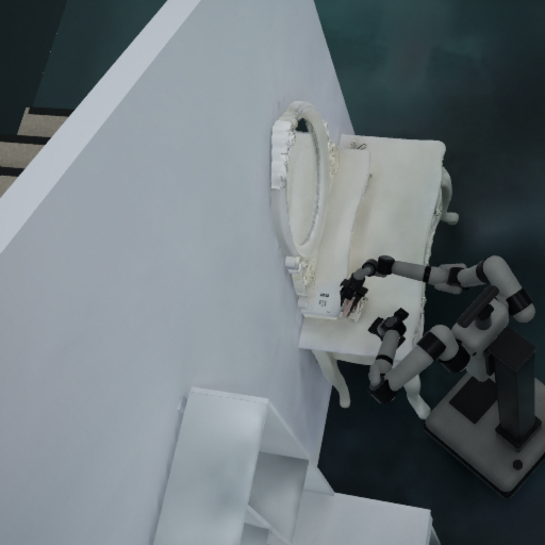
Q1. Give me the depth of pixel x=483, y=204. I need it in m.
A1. Around 5.28 m.

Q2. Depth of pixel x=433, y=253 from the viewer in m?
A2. Roughly 5.23 m.

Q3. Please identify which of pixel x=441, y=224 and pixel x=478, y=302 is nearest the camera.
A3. Going with pixel x=478, y=302.

